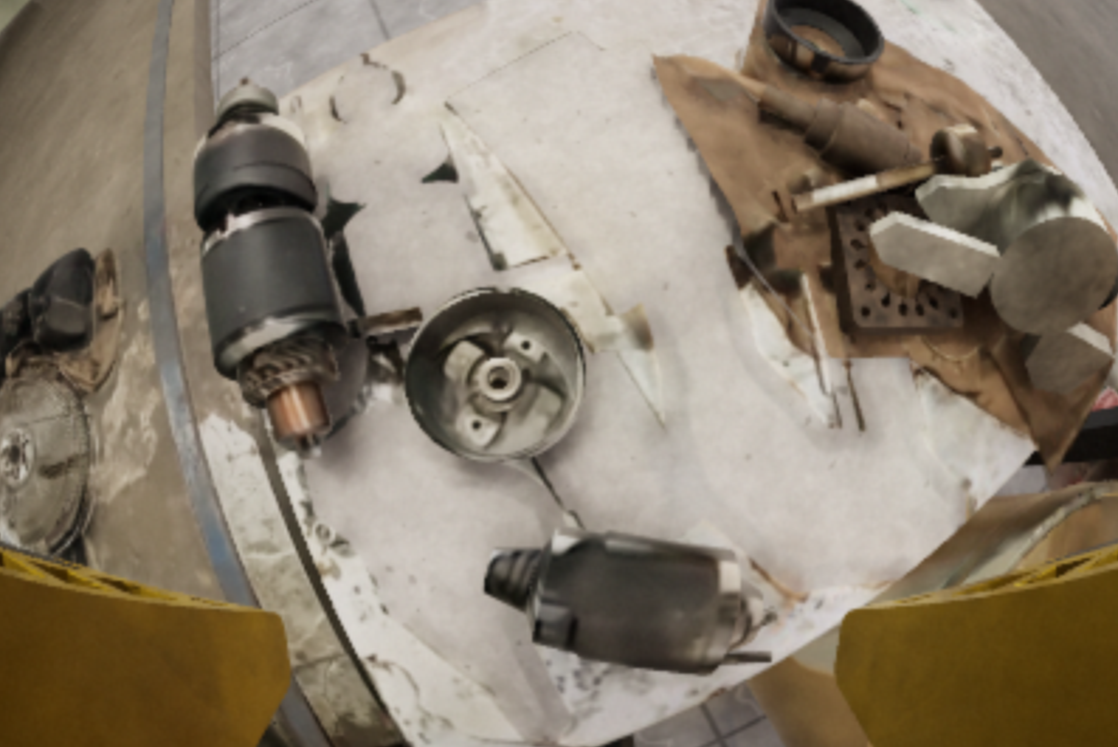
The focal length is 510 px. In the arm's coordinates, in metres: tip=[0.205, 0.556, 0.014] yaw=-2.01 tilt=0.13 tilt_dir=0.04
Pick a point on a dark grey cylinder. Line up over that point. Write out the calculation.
Dark grey cylinder: pixel (635, 599)
Going straight down, the gripper lands at: (577, 564)
Error right in the image ≈ 0.019 m
Error up in the image ≈ -0.011 m
Image right, in the arm's axes = (cos(yaw), sin(yaw)) = (cos(-2.01), sin(-2.01)) = (-0.425, -0.905)
Image up, in the arm's axes = (-sin(yaw), cos(yaw)) = (0.905, -0.425)
Move = error right × image right + error up × image up = 0.019 × (-0.425, -0.905) + (-0.011) × (0.905, -0.425) = (-0.018, -0.013) m
Goal = tip + move = (0.205, 0.556) + (-0.018, -0.013) = (0.187, 0.543) m
Length of the move = √((-0.018)² + (-0.013)²) = 0.022 m
Lined up to begin with (within 0.02 m)? 0.022 ≥ 0.02, so no
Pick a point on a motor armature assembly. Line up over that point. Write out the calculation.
Motor armature assembly: pixel (252, 311)
Going straight down, the gripper lands at: (577, 564)
Error right in the image ≈ -0.119 m
Error up in the image ≈ 0.084 m
Image right, in the arm's axes = (cos(yaw), sin(yaw)) = (cos(-2.01), sin(-2.01)) = (-0.425, -0.905)
Image up, in the arm's axes = (-sin(yaw), cos(yaw)) = (0.905, -0.425)
Move = error right × image right + error up × image up = -0.119 × (-0.425, -0.905) + 0.084 × (0.905, -0.425) = (0.127, 0.072) m
Goal = tip + move = (0.205, 0.556) + (0.127, 0.072) = (0.332, 0.628) m
Length of the move = √(0.127² + 0.072²) = 0.146 m
Lined up to begin with (within 0.02 m)? 0.146 ≥ 0.02, so no
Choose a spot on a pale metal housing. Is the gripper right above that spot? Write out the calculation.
Pale metal housing: pixel (1023, 257)
Going straight down, the gripper lands at: (577, 564)
Error right in the image ≈ 0.196 m
Error up in the image ≈ 0.103 m
Image right, in the arm's axes = (cos(yaw), sin(yaw)) = (cos(-2.01), sin(-2.01)) = (-0.425, -0.905)
Image up, in the arm's axes = (-sin(yaw), cos(yaw)) = (0.905, -0.425)
Move = error right × image right + error up × image up = 0.196 × (-0.425, -0.905) + 0.103 × (0.905, -0.425) = (0.010, -0.221) m
Goal = tip + move = (0.205, 0.556) + (0.010, -0.221) = (0.215, 0.335) m
Length of the move = √(0.010² + (-0.221)²) = 0.221 m
Lined up (within 0.02 m)? 0.221 ≥ 0.02, so no
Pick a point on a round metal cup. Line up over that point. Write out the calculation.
Round metal cup: pixel (519, 365)
Going straight down, the gripper lands at: (577, 564)
Error right in the image ≈ -0.025 m
Error up in the image ≈ 0.076 m
Image right, in the arm's axes = (cos(yaw), sin(yaw)) = (cos(-2.01), sin(-2.01)) = (-0.425, -0.905)
Image up, in the arm's axes = (-sin(yaw), cos(yaw)) = (0.905, -0.425)
Move = error right × image right + error up × image up = -0.025 × (-0.425, -0.905) + 0.076 × (0.905, -0.425) = (0.079, -0.010) m
Goal = tip + move = (0.205, 0.556) + (0.079, -0.010) = (0.284, 0.546) m
Length of the move = √(0.079² + (-0.010)²) = 0.080 m
Lined up to begin with (within 0.02 m)? 0.080 ≥ 0.02, so no
